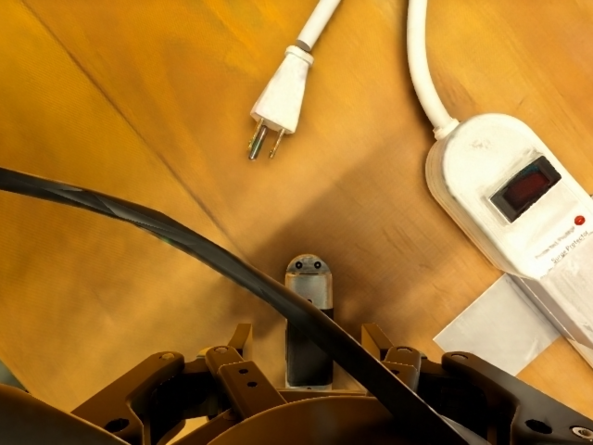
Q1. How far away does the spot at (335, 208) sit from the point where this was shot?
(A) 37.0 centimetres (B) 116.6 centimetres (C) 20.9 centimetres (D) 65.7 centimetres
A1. (C) 20.9 centimetres

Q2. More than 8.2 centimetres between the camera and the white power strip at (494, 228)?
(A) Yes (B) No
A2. (A) Yes

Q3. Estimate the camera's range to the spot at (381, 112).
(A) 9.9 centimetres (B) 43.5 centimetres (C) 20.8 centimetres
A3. (C) 20.8 centimetres

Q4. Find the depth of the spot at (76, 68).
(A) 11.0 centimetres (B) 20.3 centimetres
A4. (B) 20.3 centimetres

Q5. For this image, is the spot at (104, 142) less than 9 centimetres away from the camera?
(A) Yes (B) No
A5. (B) No

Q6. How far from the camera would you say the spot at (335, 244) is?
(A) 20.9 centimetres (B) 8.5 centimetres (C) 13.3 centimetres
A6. (A) 20.9 centimetres

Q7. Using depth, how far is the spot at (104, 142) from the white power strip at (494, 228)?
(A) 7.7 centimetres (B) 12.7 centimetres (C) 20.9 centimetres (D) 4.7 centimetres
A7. (C) 20.9 centimetres

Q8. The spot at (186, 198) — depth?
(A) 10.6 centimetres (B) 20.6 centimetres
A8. (B) 20.6 centimetres

